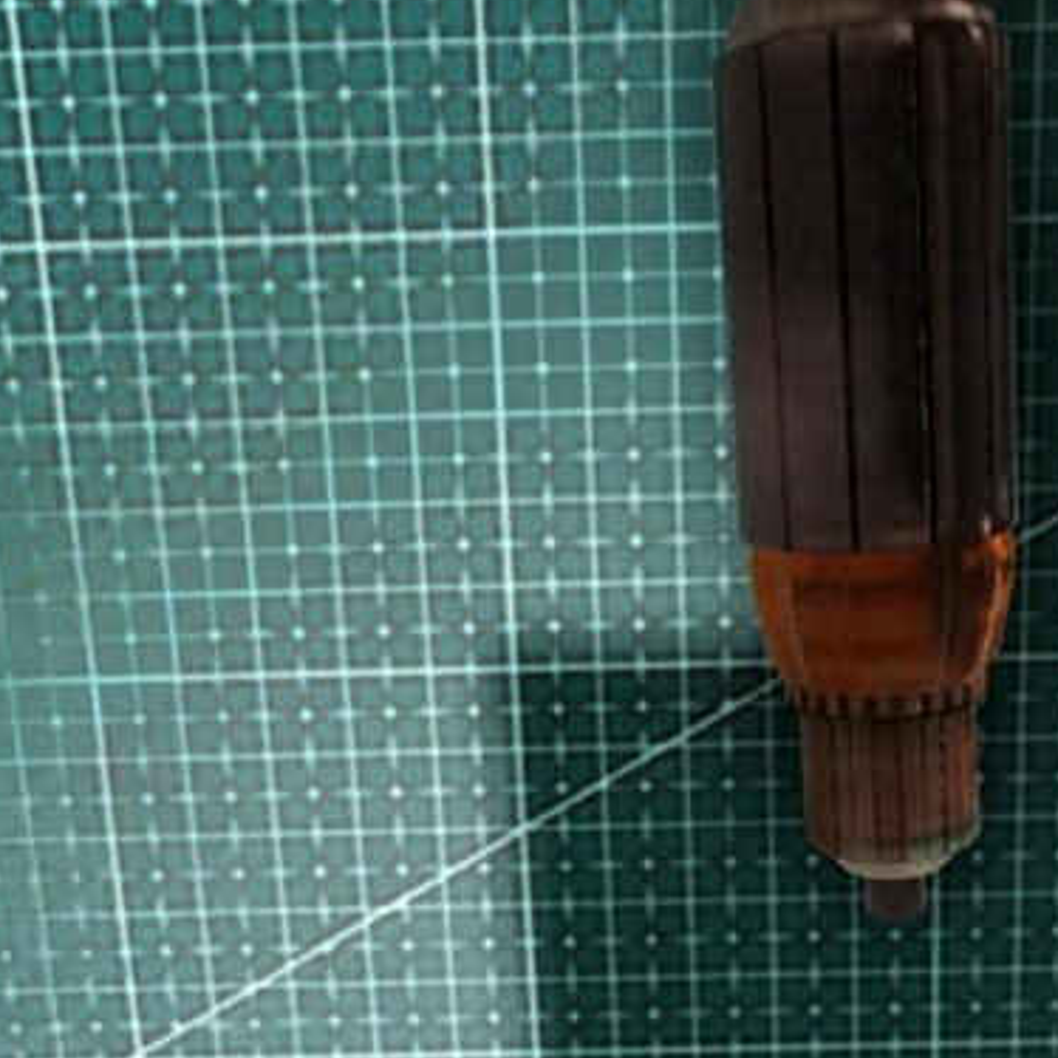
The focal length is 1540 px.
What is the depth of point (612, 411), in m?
0.175
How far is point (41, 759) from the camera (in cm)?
18.5
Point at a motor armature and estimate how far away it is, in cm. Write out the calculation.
Pixel: (835, 487)
Opposite edges: (721, 247), (1012, 241)
Span in pixels = √((1012 − 721)² + (247 − 241)²) = 291 px
True span ≈ 2.8 cm
Depth = focal length × true span / span in pixels = 1540 × 2.8 / 291 = 14.8 cm
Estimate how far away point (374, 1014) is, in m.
0.193
